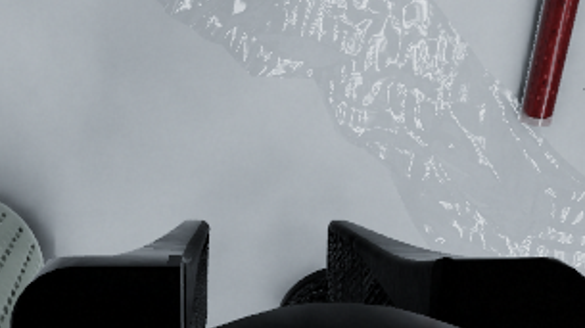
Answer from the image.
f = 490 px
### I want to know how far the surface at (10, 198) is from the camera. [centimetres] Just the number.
26.1

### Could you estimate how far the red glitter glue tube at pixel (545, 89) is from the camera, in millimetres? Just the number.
254

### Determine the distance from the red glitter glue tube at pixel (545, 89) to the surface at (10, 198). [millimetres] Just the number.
285

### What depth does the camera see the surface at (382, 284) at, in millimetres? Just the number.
101

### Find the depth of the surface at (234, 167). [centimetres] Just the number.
26.8

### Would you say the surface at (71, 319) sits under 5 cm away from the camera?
No.

